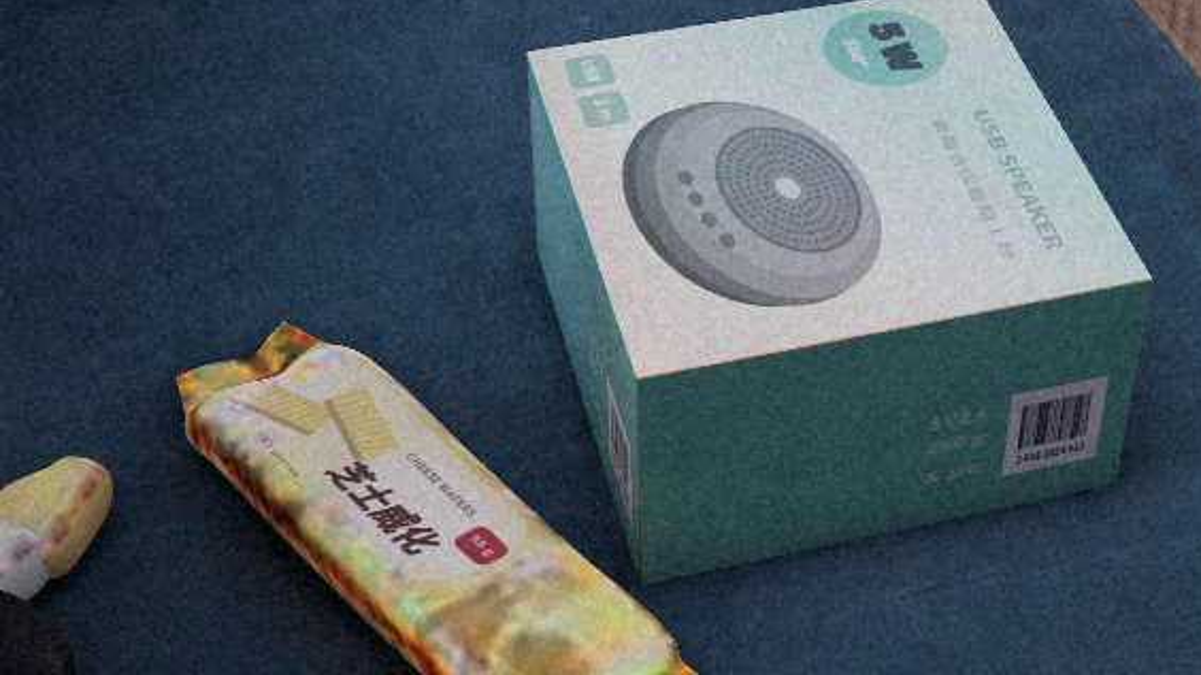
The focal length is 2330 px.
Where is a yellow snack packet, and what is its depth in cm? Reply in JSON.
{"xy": [514, 571], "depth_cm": 69.9}
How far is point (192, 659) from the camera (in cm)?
70.9
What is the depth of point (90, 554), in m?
0.739
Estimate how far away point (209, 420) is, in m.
0.749
